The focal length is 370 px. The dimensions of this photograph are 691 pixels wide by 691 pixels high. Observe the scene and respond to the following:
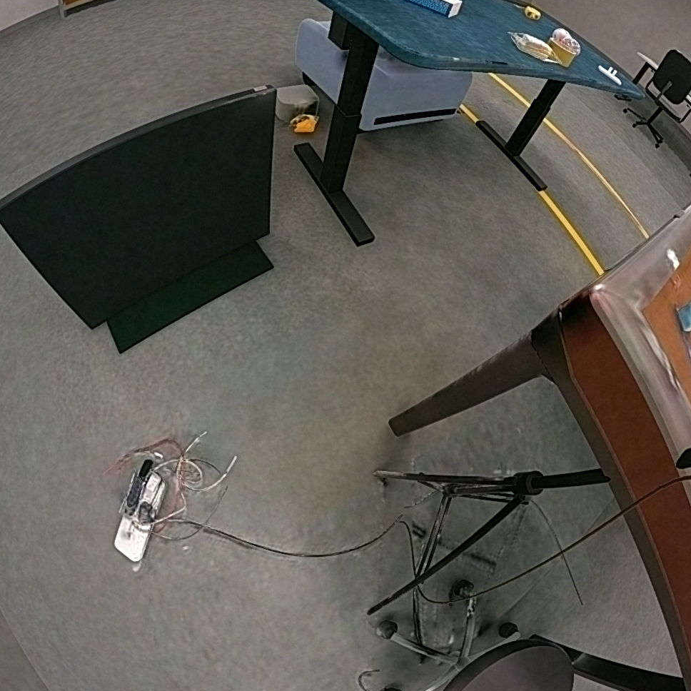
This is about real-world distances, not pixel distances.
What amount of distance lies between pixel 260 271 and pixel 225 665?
118.7cm

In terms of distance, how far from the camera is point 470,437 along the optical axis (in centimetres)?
105.8

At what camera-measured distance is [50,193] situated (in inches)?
20.44

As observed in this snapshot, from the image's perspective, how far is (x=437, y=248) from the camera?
1306 mm

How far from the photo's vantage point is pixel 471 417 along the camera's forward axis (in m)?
1.084

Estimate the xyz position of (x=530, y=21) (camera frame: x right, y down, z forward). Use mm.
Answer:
(735, -1270, 906)

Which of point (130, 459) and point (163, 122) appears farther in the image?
point (130, 459)

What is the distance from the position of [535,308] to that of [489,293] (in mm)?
214

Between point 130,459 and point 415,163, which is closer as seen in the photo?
point 130,459

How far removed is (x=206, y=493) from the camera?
87.3 centimetres

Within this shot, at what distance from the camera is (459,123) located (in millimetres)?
1701

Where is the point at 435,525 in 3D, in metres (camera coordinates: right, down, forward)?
(0.210, 0.436, 0.791)

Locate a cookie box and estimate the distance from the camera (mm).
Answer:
(431, 3), 627 mm

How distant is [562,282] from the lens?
138.1cm

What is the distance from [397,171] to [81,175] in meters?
1.238

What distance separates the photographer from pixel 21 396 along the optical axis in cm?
82.9

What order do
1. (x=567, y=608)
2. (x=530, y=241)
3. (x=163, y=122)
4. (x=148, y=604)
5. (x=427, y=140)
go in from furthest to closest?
(x=427, y=140), (x=530, y=241), (x=567, y=608), (x=148, y=604), (x=163, y=122)

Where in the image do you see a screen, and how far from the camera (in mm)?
(84,220), 639 mm

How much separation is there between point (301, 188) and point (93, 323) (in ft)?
2.909
